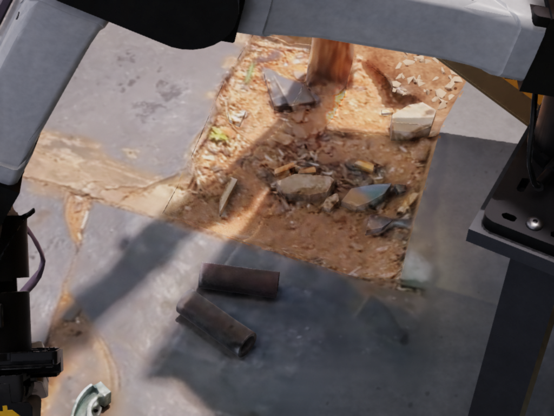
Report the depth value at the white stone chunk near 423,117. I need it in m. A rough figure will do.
approx. 1.7 m

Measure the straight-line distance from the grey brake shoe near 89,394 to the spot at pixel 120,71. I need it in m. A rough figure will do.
approx. 0.5 m

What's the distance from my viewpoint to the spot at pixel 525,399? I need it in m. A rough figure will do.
approx. 1.2 m

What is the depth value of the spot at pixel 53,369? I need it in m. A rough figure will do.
approx. 1.1 m

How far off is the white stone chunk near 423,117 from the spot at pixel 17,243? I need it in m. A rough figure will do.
approx. 0.7 m

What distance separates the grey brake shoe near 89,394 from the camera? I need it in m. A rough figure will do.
approx. 1.4 m

